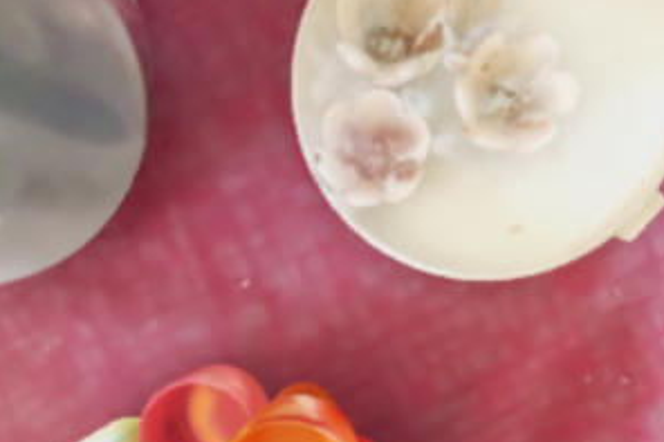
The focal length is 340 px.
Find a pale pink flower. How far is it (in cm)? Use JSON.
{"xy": [517, 124], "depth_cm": 8.2}
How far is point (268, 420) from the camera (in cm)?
6.7
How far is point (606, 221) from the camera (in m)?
0.08
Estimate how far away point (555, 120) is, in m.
0.08
